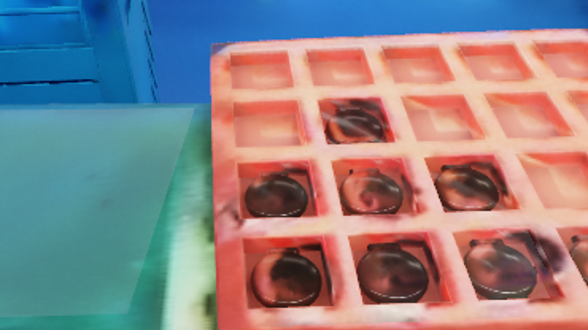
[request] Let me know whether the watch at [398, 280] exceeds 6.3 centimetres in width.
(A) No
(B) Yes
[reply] A
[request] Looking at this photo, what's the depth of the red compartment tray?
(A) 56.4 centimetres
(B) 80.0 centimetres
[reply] A
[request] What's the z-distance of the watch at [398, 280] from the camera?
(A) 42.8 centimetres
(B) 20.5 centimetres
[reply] A
